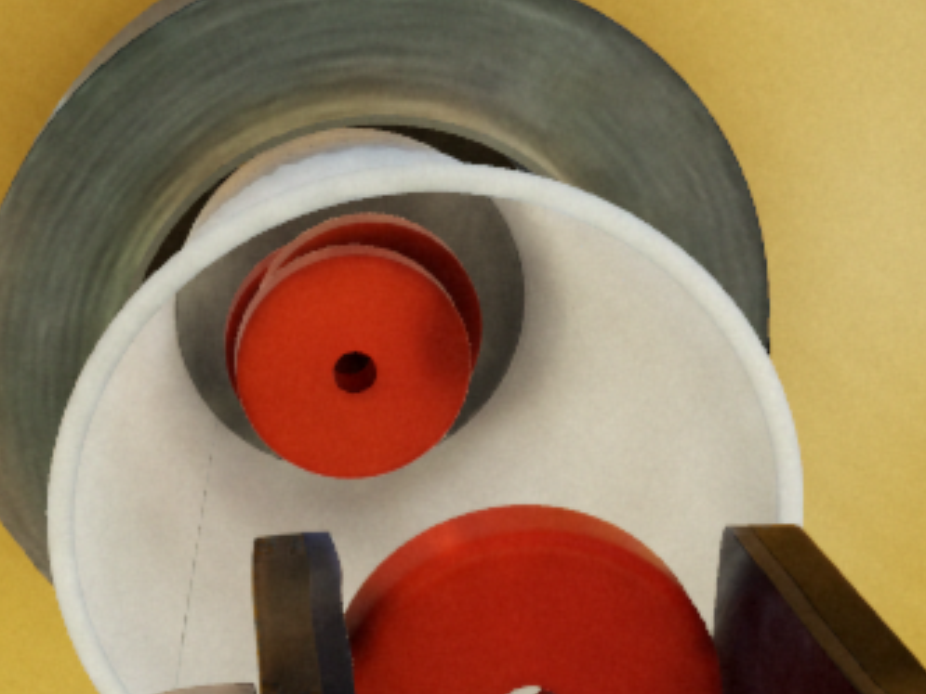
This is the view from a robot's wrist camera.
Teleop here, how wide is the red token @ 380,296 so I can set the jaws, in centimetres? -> 3.7 cm
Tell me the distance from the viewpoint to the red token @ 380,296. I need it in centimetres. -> 26.9 cm
